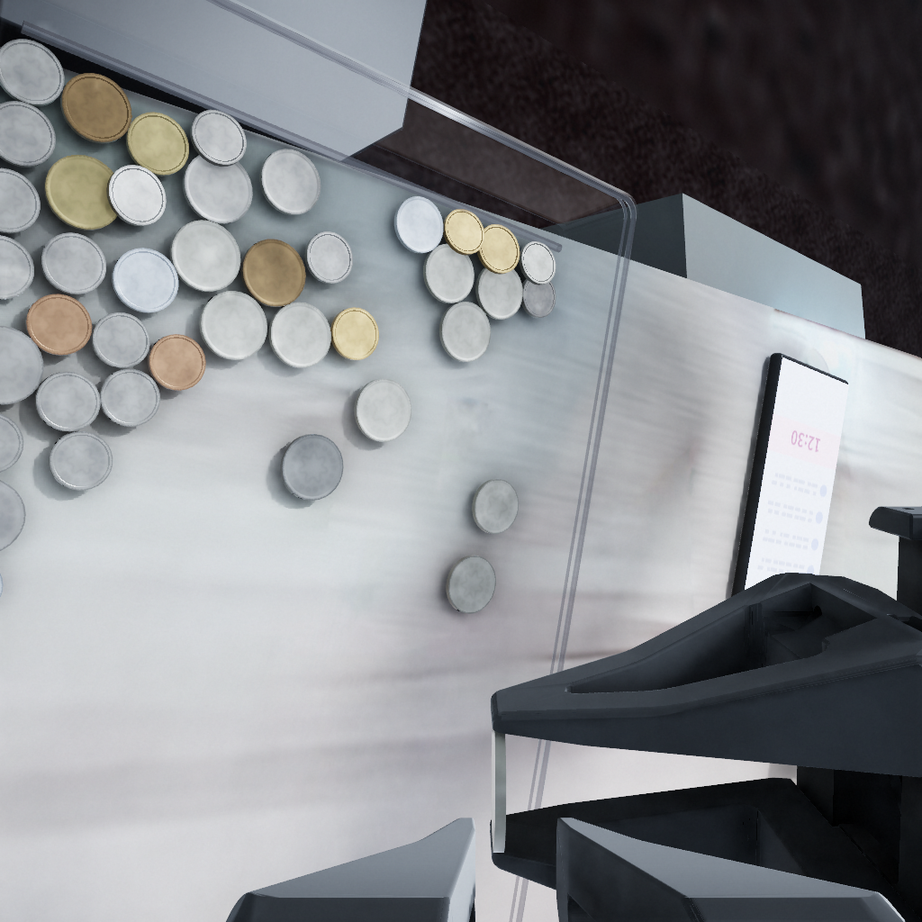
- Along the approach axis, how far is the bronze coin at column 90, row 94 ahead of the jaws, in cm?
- 13.7 cm.
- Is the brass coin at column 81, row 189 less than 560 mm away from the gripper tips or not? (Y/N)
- Y.
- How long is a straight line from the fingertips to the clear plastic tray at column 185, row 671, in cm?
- 18.8 cm.
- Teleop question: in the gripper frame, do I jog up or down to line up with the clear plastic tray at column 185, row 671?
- Down.
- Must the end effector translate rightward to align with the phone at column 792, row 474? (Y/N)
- Y.
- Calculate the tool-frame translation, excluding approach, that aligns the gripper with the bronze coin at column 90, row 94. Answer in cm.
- 12.6 cm to the left, 17.4 cm up.
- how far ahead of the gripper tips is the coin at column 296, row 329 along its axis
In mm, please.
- 177 mm.
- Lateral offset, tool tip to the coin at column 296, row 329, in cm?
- 6.9 cm to the left.
